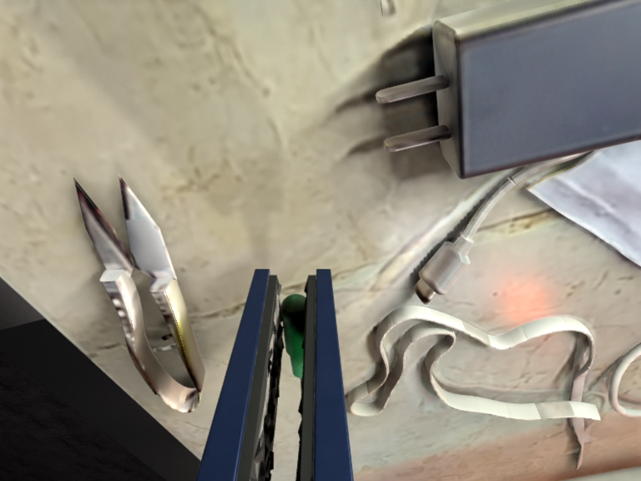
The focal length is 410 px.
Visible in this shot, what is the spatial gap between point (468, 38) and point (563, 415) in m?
0.18

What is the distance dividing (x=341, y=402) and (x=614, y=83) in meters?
0.09

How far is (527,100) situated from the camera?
0.09m

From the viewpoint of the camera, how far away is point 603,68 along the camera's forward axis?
0.09 m

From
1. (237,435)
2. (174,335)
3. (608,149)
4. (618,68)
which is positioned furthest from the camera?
(174,335)

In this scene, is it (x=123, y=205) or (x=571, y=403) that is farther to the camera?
(x=571, y=403)

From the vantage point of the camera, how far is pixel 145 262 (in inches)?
5.24

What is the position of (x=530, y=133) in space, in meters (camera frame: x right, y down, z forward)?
(0.049, -0.025, 0.097)

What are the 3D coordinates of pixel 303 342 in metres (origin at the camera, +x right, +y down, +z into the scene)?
(-0.004, 0.022, 0.090)

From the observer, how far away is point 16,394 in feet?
4.49

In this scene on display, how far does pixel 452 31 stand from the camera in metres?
0.09

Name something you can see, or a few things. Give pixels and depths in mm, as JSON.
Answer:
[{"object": "white elastic strip", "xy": [443, 321], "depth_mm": 156}, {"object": "metal thread snips", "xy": [145, 261], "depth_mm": 133}]

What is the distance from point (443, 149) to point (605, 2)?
0.04 meters

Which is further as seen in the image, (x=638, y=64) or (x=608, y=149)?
(x=608, y=149)

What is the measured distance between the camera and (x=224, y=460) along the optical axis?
6.5 centimetres

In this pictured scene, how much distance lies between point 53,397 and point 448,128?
1675 millimetres

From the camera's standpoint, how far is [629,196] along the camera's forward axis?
128 mm

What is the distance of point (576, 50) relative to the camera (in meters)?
0.09
